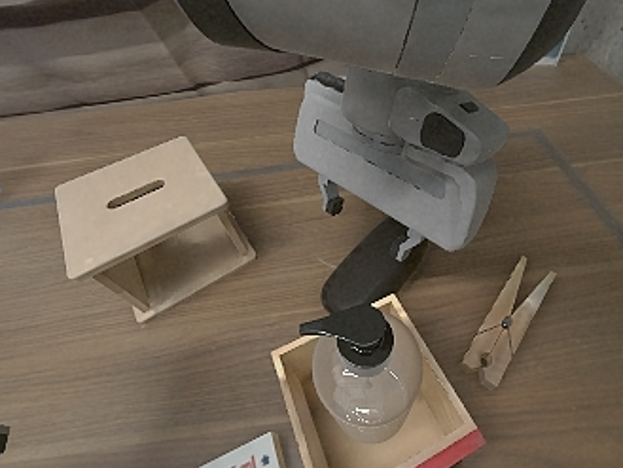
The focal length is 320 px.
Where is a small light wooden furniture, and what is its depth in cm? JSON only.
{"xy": [125, 207], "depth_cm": 32.7}
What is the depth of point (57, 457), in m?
0.289
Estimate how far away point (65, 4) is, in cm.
48.5
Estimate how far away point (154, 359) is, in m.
0.339
